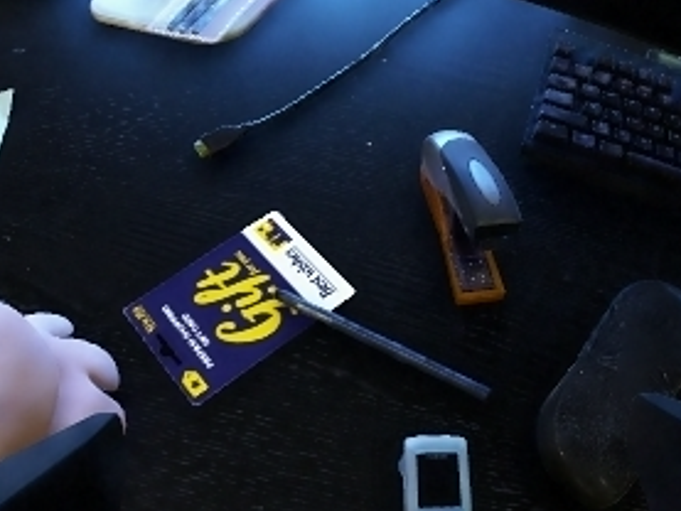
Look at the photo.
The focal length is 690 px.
Operator: Determine the additional camera distance of the gift card at (207, 335) over the black glasses case at (576, 448). I need it in inches. No need to be exact.
Robot: 3 inches.
Operator: Please report the distance between the lens and pixel (667, 386). I need it in inches. No need to be exact.
Robot: 15 inches.
Operator: Figure out whether pixel (65, 399) or pixel (669, 251) is nearer the camera.
Robot: Pixel (65, 399).
Operator: How much distance separates the camera from the black keyboard at (591, 119) in inches? No need to be exact.
Robot: 21 inches.
Operator: What distance is pixel (72, 367) from the camera at in inches? No need to be exact.
Robot: 15 inches.
Operator: Give the depth of pixel (74, 487) relative to the camera. I need it in inches. No need to be exact.
Robot: 3 inches.
